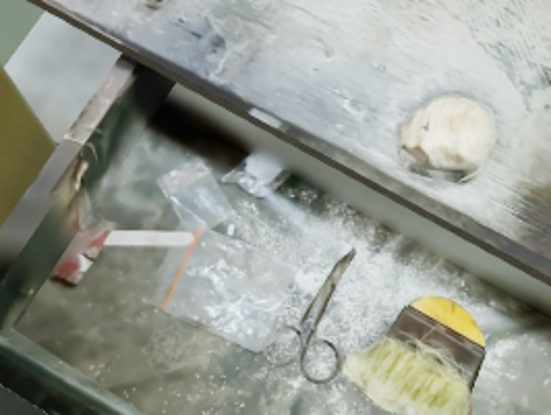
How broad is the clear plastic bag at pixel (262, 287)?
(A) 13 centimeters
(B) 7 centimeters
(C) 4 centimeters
B
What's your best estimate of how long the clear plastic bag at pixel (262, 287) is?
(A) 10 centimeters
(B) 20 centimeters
A
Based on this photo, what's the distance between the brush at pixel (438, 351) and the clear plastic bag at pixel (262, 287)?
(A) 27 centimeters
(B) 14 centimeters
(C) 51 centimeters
B
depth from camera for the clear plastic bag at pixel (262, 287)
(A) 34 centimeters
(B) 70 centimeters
B
